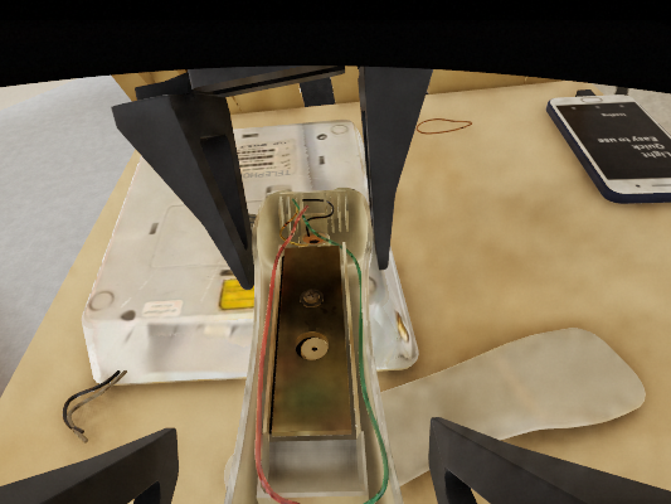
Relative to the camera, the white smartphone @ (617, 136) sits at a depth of 14.7 in.
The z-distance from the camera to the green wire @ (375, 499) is 4.4 in.
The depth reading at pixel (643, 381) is 9.2 in.
